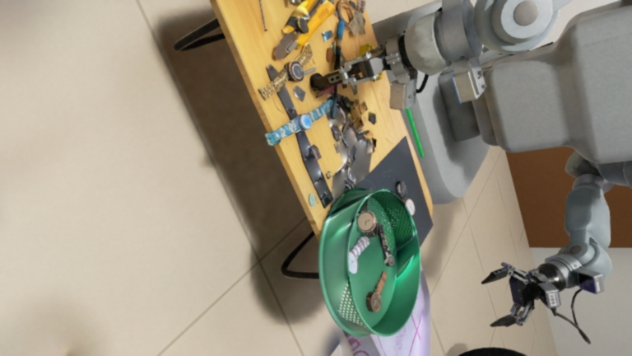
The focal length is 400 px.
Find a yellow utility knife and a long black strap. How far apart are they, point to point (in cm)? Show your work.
Yellow utility knife: at (318, 12), depth: about 69.5 cm
Long black strap: at (318, 180), depth: about 66.1 cm
Difference in the image plane: about 29.4 cm
Depth difference = 69.5 - 66.1 = 3.4 cm
Total distance = sqrt(difference in the image plane^2 + depth difference^2) = sqrt(29.4^2 + 3.4^2) = 29.6 cm
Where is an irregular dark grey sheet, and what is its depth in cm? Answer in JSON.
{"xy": [345, 122], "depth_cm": 74.6}
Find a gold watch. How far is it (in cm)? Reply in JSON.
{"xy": [267, 91], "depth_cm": 58.8}
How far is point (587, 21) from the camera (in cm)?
74.4
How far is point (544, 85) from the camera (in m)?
0.82
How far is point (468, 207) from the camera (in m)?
1.95
